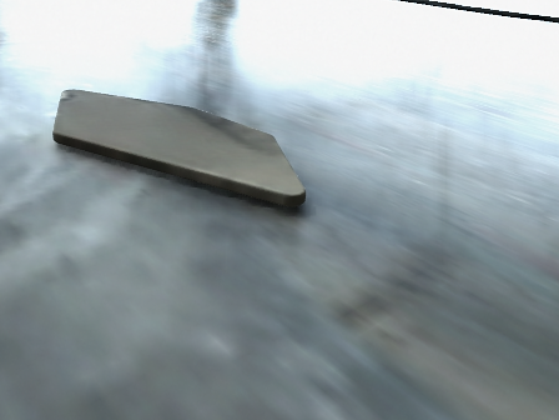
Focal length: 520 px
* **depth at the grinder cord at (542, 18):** 76.2 cm
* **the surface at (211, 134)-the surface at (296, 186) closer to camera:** The surface at (296, 186)
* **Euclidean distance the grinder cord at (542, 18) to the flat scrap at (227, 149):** 75.0 cm
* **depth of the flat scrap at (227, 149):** 17.7 cm
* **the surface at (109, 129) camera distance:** 18.2 cm
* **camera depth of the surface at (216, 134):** 18.9 cm
